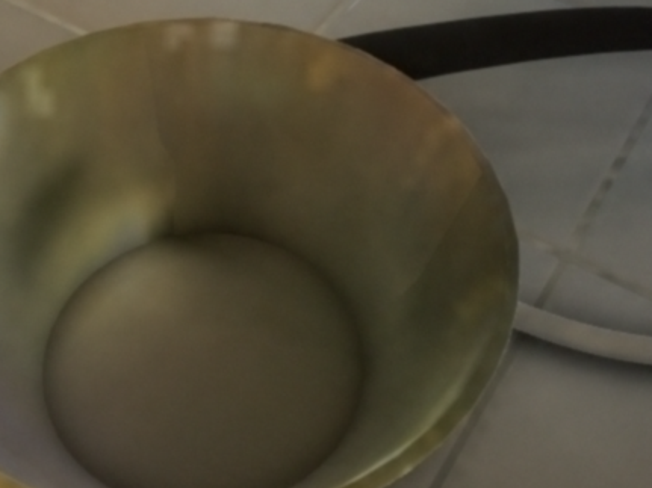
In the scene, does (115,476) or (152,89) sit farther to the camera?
(152,89)

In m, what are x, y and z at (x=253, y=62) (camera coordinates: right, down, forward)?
(-0.019, -0.047, 0.241)

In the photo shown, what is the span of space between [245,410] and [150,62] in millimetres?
93

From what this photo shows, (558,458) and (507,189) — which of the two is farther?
(507,189)

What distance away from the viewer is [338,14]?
336 millimetres

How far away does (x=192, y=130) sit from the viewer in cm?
25.1

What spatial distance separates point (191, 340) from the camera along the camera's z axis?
243 millimetres

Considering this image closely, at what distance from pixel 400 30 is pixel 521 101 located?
5.6cm

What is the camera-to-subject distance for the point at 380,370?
0.234m

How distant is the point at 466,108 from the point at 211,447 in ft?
0.485

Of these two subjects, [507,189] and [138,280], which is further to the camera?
[507,189]

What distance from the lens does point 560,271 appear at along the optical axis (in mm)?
271

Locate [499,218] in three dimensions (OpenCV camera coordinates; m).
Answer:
(0.037, -0.005, 0.202)

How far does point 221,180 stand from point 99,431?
0.256 feet

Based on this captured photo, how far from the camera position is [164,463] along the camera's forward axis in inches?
8.69

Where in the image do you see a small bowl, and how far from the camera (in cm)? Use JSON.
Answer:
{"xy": [83, 204], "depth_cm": 24.7}

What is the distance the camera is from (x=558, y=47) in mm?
274

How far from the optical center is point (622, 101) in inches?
12.45
